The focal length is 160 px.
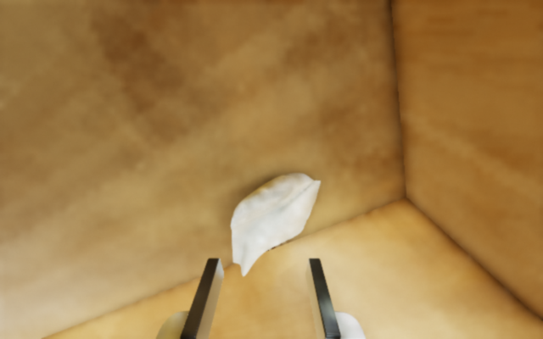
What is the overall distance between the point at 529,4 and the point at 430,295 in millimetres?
140

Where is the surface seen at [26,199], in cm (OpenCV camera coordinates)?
(-18.9, 2.3, 12.2)

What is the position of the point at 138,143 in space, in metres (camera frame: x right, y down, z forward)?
(-0.090, -0.017, 0.107)

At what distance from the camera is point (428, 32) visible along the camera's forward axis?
69 millimetres

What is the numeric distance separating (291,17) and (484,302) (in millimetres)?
188

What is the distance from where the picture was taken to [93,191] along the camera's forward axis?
0.403 feet

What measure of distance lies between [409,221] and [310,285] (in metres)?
0.11

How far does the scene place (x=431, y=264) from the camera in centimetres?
11.0

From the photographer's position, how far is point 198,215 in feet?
0.47

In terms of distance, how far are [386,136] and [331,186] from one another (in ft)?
0.18

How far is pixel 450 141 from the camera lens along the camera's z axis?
82mm

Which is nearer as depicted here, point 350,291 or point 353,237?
point 350,291

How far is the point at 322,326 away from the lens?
0.07m

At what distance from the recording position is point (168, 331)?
7.3cm

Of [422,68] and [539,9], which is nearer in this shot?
[539,9]

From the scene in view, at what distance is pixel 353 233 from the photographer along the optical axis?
150 mm

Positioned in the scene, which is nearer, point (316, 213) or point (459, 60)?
point (459, 60)
